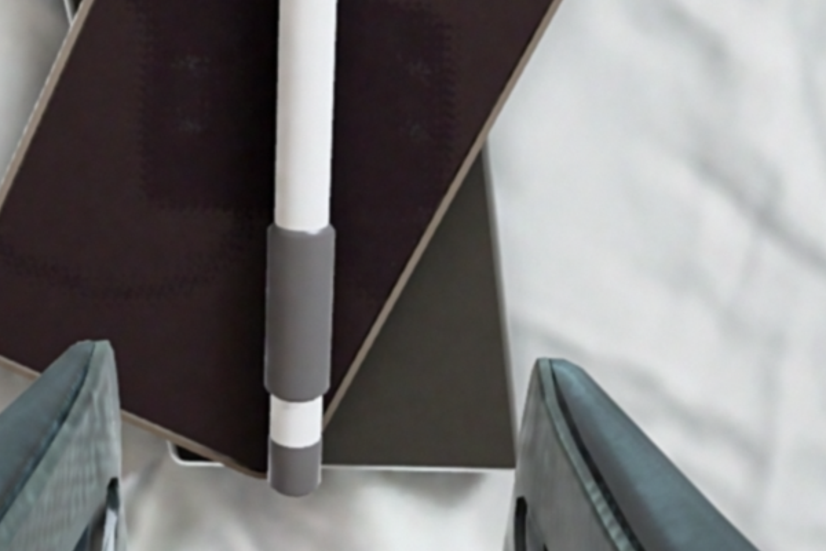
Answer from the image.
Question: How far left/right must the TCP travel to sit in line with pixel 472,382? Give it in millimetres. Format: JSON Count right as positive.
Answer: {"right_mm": 29}

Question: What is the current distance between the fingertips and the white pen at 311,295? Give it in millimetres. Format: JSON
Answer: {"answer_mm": 87}

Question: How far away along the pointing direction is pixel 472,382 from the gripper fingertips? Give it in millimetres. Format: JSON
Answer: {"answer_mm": 85}

